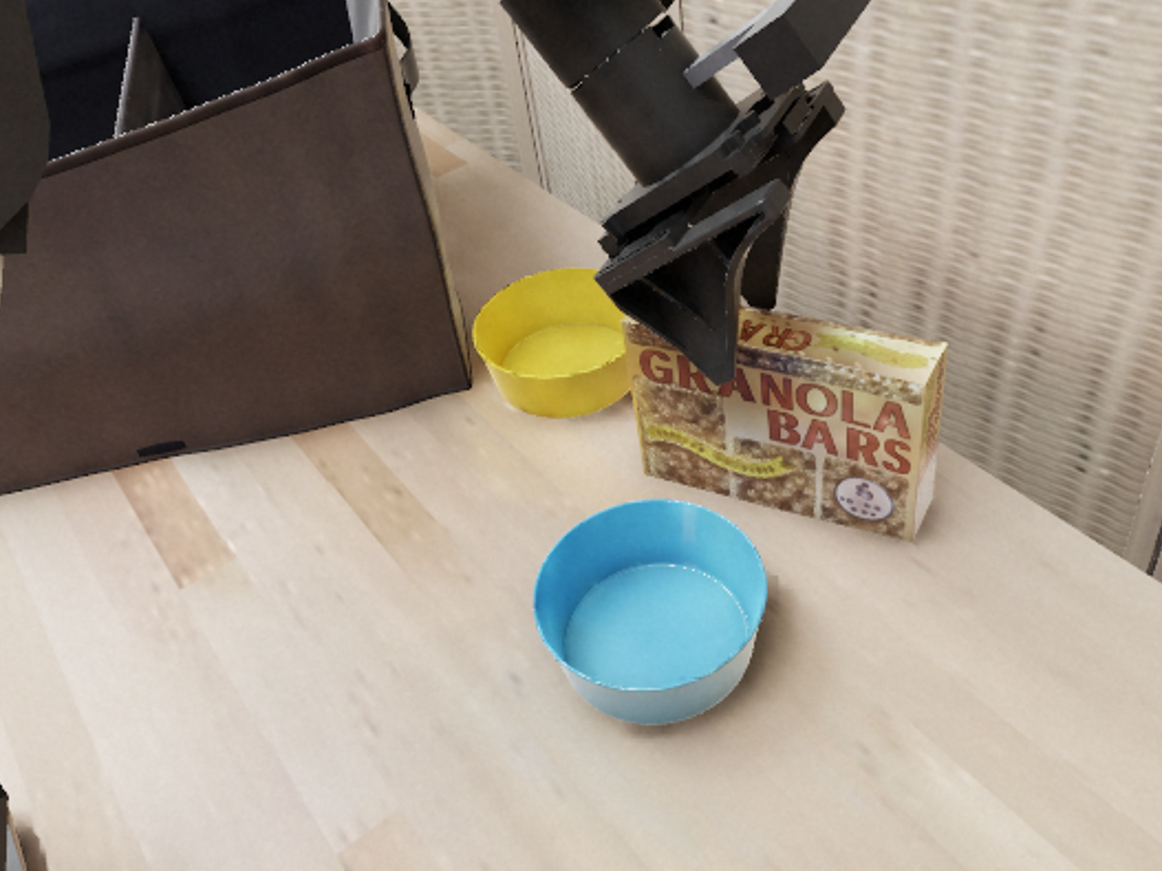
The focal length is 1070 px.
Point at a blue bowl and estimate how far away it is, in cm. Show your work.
Position in the image: (691, 603)
Edge pixels: (563, 670), (753, 542)
Size in the image = √((753 − 563)² + (670 − 542)²) = 229 px
Physical size ≈ 11.6 cm
Distance from the camera = focal length × physical size / size in the image = 1070 × 11.6 / 229 = 54.2 cm
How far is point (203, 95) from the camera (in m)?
0.879
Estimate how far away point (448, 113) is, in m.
1.268
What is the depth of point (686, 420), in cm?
60.2
